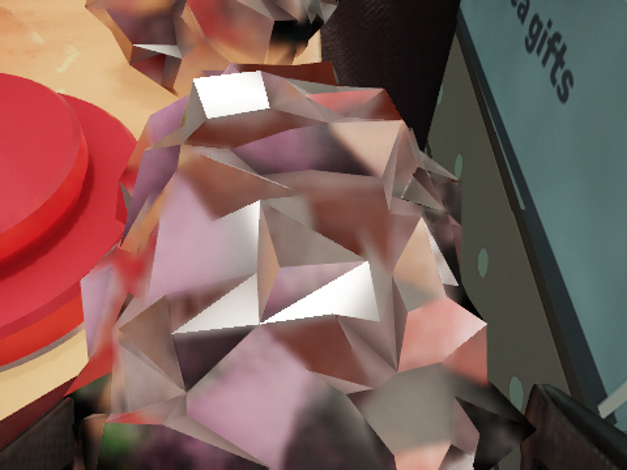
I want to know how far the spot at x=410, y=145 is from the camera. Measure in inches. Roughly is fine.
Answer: It's about 4 inches away.
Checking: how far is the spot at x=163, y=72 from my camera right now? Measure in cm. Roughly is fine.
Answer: 20 centimeters, roughly.
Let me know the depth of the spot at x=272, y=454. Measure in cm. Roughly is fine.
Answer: About 7 centimeters.
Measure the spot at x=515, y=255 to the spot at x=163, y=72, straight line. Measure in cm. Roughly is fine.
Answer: It's about 22 centimeters.
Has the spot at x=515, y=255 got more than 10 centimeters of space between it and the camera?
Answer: Yes.
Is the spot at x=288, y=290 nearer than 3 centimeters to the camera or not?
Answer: No.
